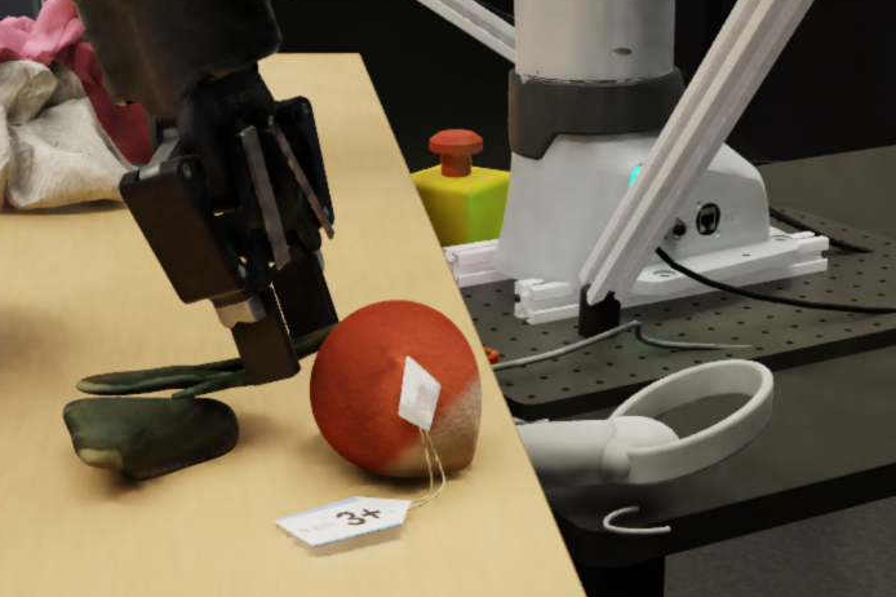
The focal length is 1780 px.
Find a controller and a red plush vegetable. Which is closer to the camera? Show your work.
Controller: at (648, 459), depth ≈ 92.6 cm
Red plush vegetable: at (395, 354), depth ≈ 70.6 cm
Depths: 70.6 < 92.6
Answer: red plush vegetable
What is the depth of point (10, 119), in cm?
114.1
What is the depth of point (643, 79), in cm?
120.5
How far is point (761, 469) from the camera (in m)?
1.013
